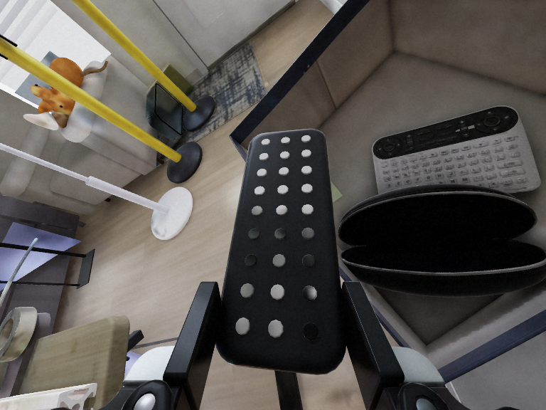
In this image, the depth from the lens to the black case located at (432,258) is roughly 21.9 centimetres.
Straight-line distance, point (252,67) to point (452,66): 168.6 centimetres.
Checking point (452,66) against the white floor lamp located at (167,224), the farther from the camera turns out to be the white floor lamp located at (167,224).
